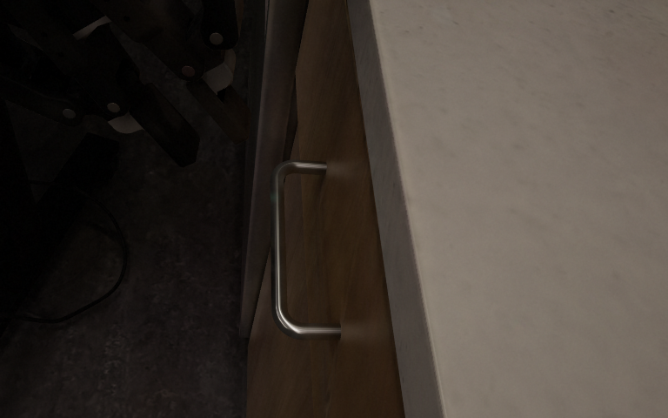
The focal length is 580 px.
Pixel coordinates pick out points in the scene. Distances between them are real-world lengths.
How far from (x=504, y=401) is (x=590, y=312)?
4.4 centimetres

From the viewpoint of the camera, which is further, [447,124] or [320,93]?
[320,93]

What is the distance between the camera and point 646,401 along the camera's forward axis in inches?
6.21

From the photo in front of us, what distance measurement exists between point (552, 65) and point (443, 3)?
5.5 centimetres

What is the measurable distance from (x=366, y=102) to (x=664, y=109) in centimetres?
12.6

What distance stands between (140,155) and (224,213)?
0.778 ft

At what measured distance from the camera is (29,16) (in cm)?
20.5

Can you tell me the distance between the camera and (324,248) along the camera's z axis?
32.3 centimetres

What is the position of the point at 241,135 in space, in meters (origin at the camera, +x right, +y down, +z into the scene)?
(-0.041, -0.033, 0.257)

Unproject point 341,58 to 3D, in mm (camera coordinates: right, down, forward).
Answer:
(4, -81, 313)

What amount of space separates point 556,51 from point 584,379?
0.15 m

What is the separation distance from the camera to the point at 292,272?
516 millimetres

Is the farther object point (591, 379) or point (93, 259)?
point (93, 259)

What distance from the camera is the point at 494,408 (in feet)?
0.48

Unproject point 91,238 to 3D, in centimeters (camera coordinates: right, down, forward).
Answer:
(-47.2, 5.7, 113.1)

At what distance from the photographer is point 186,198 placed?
1.24 meters

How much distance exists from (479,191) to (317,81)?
21.3 centimetres

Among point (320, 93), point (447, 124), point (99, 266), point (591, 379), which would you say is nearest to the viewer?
point (591, 379)

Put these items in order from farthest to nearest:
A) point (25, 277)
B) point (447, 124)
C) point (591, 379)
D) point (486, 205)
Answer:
point (25, 277)
point (447, 124)
point (486, 205)
point (591, 379)

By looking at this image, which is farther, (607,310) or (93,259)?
(93,259)

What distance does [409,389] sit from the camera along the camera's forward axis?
0.17 meters

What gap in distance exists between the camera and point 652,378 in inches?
6.40

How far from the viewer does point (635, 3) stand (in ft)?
0.97
